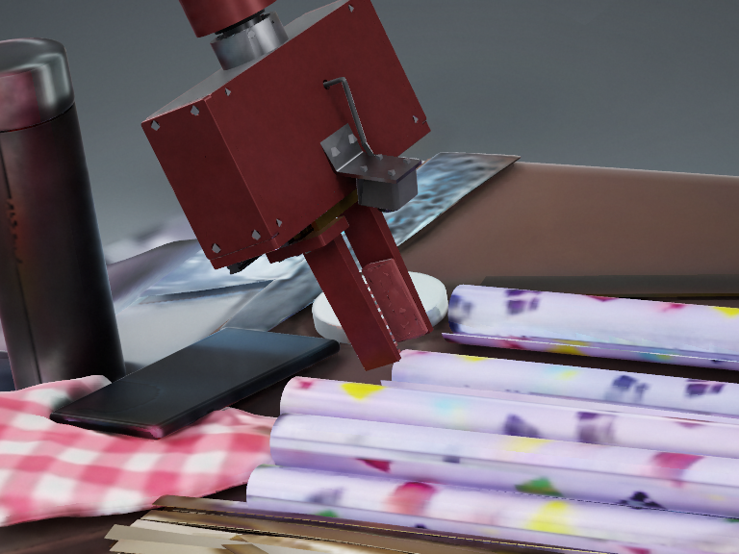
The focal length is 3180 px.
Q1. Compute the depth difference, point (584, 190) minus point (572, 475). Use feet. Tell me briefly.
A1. 1.5 feet, approximately.

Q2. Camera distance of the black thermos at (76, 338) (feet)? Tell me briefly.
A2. Its depth is about 5.8 feet.

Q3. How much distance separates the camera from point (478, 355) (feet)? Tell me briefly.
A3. The depth is 5.8 feet.

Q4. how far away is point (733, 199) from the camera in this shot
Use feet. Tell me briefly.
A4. 6.3 feet from the camera.

